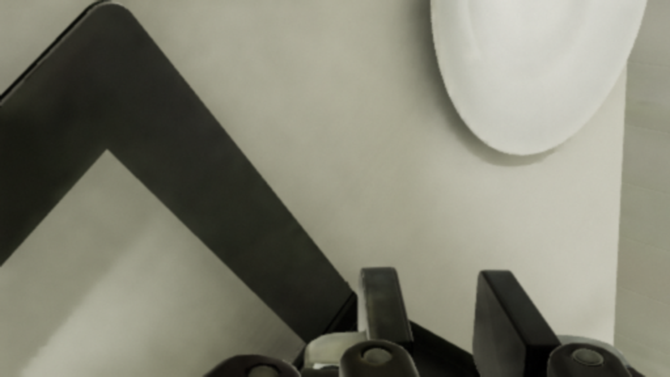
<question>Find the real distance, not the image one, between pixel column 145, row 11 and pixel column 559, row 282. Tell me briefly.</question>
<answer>It comes to 309 millimeters.</answer>
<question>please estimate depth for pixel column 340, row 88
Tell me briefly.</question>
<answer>296 millimeters.</answer>
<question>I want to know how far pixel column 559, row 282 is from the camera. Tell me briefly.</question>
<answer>450 millimeters.</answer>
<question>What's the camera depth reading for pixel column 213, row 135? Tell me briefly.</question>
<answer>Pixel column 213, row 135 sits about 204 millimeters away.</answer>
